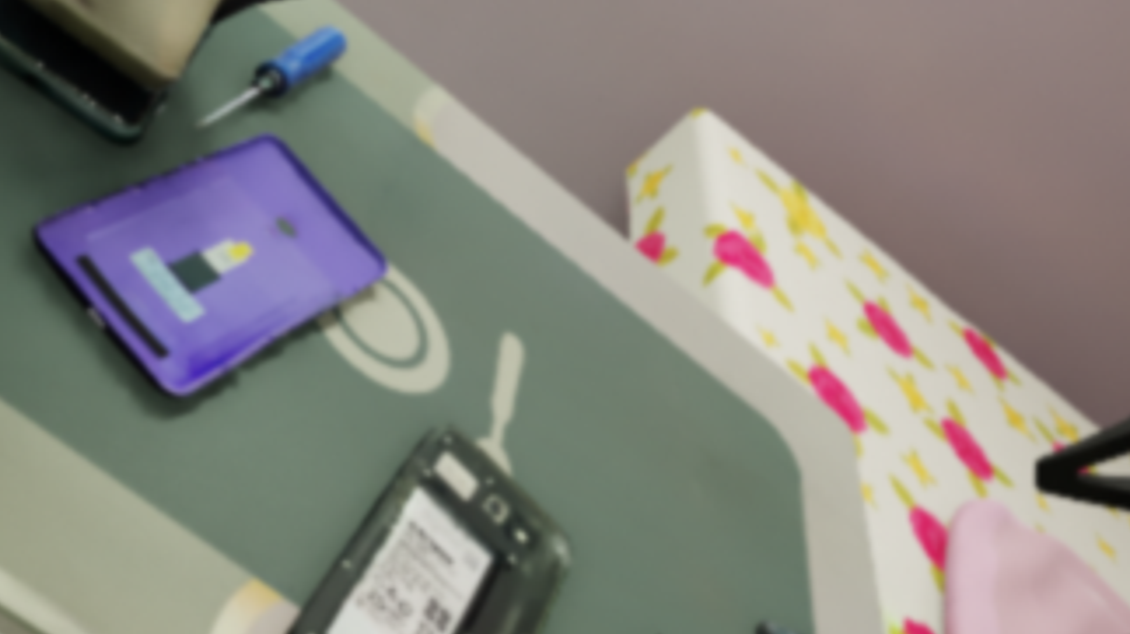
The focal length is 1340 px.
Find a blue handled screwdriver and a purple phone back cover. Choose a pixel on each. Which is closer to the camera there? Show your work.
Blue handled screwdriver: at (320, 50), depth: about 59.7 cm
Purple phone back cover: at (229, 278), depth: about 47.3 cm
Comparison: 47.3 < 59.7
Answer: purple phone back cover
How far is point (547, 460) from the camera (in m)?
0.53
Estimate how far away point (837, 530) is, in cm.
65.4
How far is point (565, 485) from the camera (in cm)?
52.9
